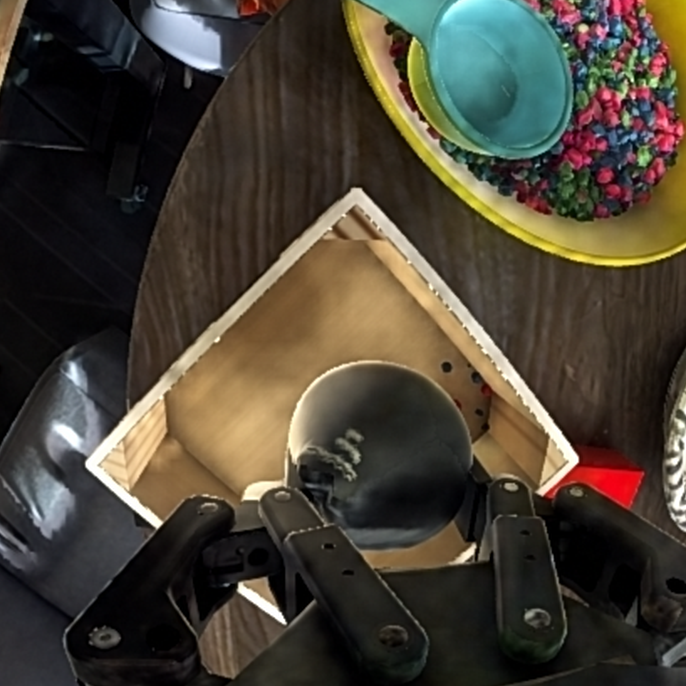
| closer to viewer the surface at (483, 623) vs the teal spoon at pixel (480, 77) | surface at (483, 623) |
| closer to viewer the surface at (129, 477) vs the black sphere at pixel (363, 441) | black sphere at pixel (363, 441) |
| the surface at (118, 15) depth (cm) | 66.4 |
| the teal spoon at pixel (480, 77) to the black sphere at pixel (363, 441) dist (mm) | 145 |
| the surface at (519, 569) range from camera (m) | 0.083 |
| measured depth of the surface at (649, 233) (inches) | 6.2 |
